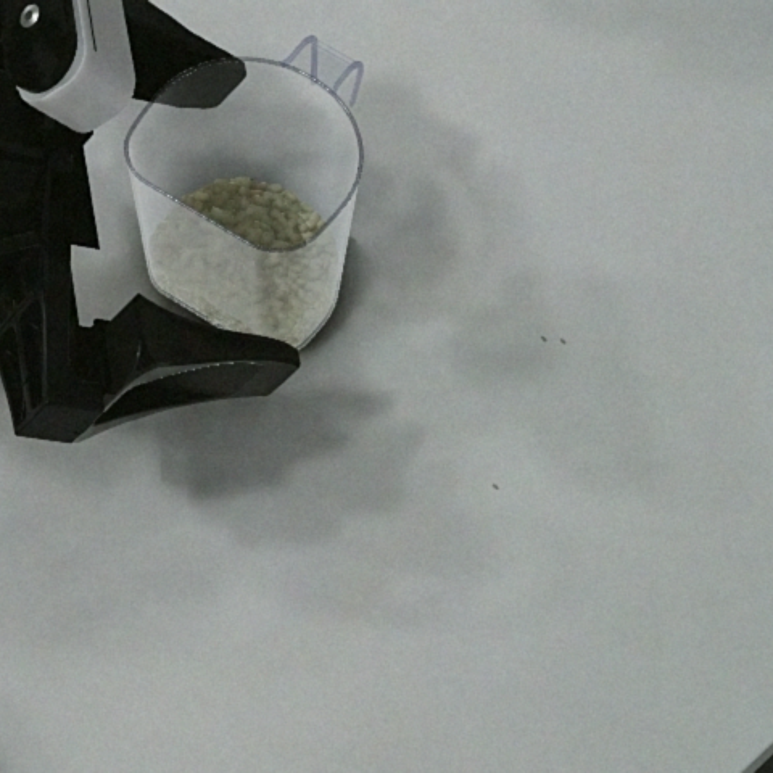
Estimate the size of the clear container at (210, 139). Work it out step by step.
True span: about 9.0 cm
Edges: (211, 322), (262, 58)
Span in pixels = sqrt((262 - 211)^2 + (322 - 58)^2) = 269 px
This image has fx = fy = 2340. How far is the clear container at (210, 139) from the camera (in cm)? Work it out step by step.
Depth = focal length * true span / span in pixels = 2340 * 9.0 / 269 = 78.3 cm
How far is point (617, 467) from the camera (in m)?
0.75
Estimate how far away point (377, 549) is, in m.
0.73
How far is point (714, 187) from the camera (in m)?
0.80
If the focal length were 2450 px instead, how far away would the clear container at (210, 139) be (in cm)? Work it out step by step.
Depth = focal length * true span / span in pixels = 2450 * 9.0 / 269 = 82.0 cm
